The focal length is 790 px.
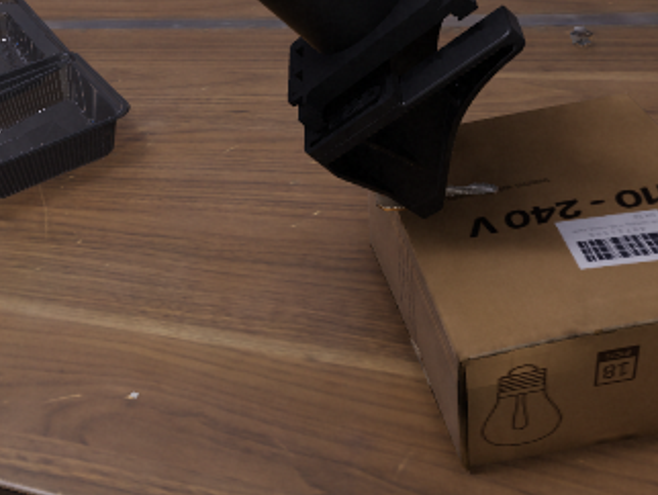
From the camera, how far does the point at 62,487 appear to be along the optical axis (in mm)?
428

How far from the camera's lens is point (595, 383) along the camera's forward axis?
0.404 meters

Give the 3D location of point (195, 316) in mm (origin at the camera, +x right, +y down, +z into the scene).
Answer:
(-85, 42, 502)

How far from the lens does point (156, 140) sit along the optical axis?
622 millimetres

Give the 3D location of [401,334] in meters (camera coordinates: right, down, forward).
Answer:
(0.037, 0.047, 0.489)

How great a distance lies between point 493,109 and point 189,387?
314 mm

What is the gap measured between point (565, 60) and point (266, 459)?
401 millimetres

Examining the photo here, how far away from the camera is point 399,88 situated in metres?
0.341

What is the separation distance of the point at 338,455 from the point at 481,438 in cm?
7.1

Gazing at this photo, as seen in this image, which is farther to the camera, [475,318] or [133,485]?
[133,485]

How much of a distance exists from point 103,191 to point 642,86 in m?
0.404

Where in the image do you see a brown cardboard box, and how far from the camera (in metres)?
[522, 299], 0.391 metres

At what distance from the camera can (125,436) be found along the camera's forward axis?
1.468ft

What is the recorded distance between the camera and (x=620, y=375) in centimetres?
40.3

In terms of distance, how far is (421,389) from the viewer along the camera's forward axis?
0.465m

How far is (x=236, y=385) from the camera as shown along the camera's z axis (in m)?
0.468

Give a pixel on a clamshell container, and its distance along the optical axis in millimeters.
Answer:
(23, 125), 645 millimeters
